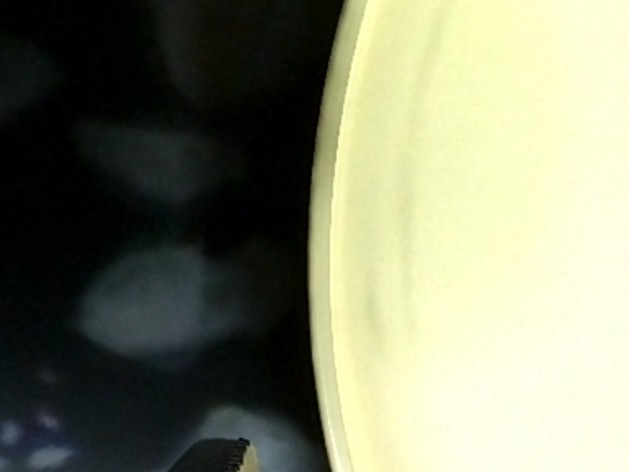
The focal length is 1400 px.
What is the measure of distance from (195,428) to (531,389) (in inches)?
1.57

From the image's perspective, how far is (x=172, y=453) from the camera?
6.28 inches

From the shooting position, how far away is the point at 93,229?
15.4cm

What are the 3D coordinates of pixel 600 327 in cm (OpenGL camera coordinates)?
(3.4, -1.1, -16.7)

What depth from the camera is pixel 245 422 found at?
6.35 inches

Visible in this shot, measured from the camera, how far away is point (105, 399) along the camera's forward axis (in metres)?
0.157

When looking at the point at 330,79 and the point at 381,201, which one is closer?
the point at 330,79

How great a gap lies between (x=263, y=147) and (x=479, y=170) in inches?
0.98

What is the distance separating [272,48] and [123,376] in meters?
0.040

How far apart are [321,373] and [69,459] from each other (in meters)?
0.034

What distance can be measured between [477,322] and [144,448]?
4.0 centimetres

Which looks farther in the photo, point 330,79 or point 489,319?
point 489,319

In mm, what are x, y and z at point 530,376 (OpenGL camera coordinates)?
(26, -17, -166)

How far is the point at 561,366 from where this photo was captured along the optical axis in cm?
16.7

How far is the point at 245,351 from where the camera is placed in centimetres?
16.0

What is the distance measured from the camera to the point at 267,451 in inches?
6.39

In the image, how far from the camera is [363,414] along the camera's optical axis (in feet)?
0.513

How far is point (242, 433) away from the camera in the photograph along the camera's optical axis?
0.529ft

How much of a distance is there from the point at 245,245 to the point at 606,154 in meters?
0.044

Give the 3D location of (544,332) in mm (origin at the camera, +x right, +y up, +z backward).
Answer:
(27, -11, -166)
